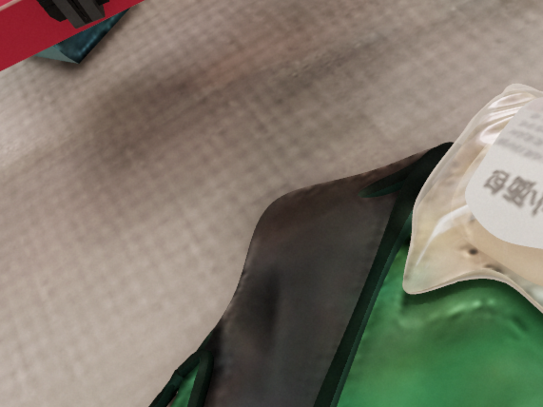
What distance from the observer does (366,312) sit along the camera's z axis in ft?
1.06

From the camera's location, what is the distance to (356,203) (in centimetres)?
37.7

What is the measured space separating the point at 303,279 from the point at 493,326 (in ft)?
0.27

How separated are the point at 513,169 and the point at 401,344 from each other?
7.0 cm

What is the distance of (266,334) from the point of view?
353 millimetres

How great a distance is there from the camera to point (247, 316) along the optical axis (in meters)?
0.36

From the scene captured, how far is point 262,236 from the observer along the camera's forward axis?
1.266ft

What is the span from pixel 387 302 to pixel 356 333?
17 mm

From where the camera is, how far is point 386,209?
1.209 ft

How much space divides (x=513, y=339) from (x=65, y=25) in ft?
0.79

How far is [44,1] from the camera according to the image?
37.7 cm

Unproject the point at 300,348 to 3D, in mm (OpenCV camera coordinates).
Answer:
(11, 54, 338)

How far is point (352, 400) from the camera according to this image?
302 mm

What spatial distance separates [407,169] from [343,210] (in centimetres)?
3.1

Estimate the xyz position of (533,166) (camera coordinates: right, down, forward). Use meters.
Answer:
(0.085, -0.012, 0.298)

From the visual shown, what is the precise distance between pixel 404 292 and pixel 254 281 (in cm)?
7.2

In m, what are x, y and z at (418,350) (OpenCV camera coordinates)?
(0.050, 0.049, 0.306)

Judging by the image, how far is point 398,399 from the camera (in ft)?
0.96
